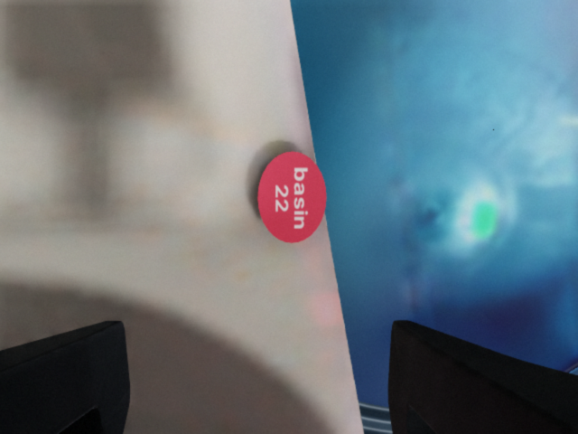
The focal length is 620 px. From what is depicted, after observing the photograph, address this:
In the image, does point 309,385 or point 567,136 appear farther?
point 567,136

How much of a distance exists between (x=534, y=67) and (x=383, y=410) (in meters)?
0.264

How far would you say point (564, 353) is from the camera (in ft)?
1.452

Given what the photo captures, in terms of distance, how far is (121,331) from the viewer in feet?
0.308

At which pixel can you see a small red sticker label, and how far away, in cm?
(280, 186), 16.2 cm

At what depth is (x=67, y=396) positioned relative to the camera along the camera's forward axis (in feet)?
0.237

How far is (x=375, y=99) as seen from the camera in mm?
383

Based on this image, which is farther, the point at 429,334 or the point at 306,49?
the point at 306,49

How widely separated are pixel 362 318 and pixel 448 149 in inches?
5.24

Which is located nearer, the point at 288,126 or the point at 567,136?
the point at 288,126

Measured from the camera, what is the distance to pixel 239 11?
0.153 metres

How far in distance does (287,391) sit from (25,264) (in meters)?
0.086

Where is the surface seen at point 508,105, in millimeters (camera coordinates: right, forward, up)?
(134, 380, 68)

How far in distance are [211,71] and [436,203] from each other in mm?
274

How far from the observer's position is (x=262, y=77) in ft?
0.523

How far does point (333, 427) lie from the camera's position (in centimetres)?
19.6

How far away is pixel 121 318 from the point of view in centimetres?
18.4

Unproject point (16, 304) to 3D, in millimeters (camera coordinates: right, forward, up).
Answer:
(-79, 180, -25)
